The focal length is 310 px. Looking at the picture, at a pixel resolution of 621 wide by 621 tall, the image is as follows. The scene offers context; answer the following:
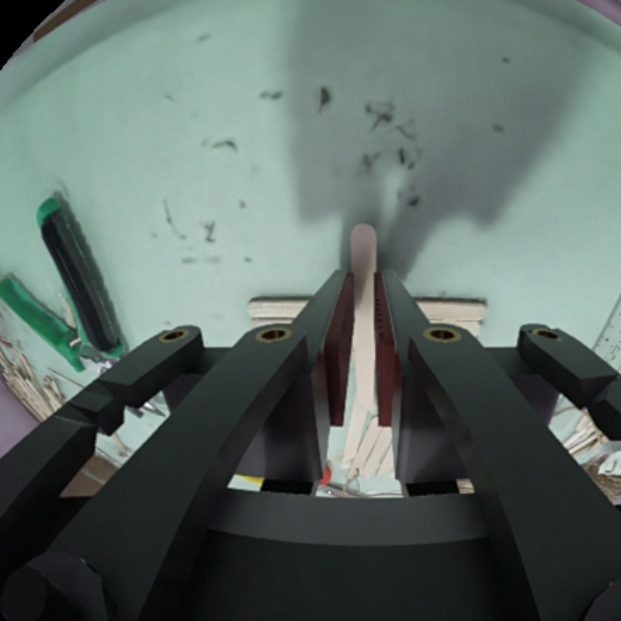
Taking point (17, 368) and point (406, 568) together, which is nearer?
point (406, 568)

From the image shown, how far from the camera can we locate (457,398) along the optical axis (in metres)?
0.029

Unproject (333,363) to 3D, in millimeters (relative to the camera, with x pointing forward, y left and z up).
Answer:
(61, -5, -10)

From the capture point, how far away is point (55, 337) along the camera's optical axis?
0.567ft

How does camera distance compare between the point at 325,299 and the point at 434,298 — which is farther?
the point at 434,298

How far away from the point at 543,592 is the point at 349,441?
221 mm

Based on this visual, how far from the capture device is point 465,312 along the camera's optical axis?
0.130 meters

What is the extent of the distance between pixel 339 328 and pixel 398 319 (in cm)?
1.3

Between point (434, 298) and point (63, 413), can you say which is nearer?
point (63, 413)

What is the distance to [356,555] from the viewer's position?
0.018 metres

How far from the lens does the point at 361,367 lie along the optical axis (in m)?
0.154

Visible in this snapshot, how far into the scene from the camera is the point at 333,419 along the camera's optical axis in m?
0.065

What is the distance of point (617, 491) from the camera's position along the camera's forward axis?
0.173m

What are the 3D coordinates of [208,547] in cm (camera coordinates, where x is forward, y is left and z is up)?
(2.0, 0.9, -1.9)

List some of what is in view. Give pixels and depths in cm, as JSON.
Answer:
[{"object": "green pruning shears", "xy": [70, 274], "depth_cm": 13.3}, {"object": "clear plastic ruler", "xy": [609, 347], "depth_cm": 12.7}, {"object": "wooden craft stick", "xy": [353, 436], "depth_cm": 20.8}]

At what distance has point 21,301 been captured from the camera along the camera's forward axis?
0.537 ft

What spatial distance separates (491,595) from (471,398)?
20 millimetres
